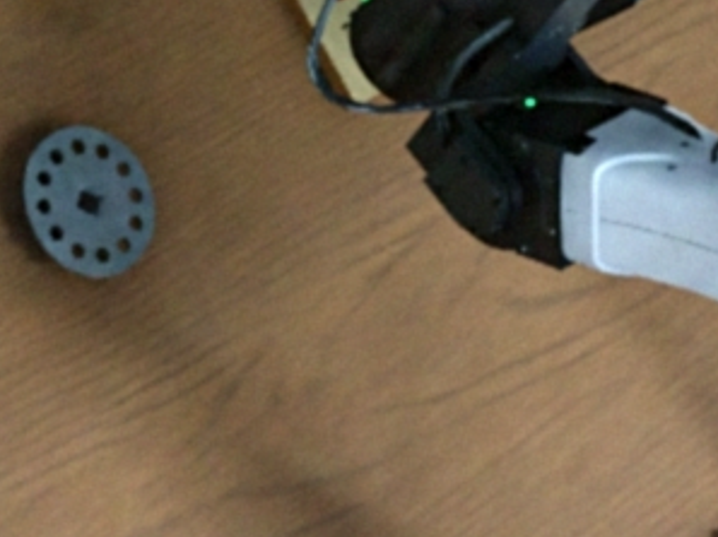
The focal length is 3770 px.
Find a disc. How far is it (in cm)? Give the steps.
Pixel: (80, 225)
Edges: (87, 127), (87, 276)
Size in the image = 276 - 127 = 149 px
Real size: about 6.9 cm
Distance from the camera = focal length * real size / size in the image = 3770 * 6.9 / 149 = 174.6 cm
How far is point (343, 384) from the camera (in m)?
1.757
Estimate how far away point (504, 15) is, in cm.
153.6
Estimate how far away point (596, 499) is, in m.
1.826
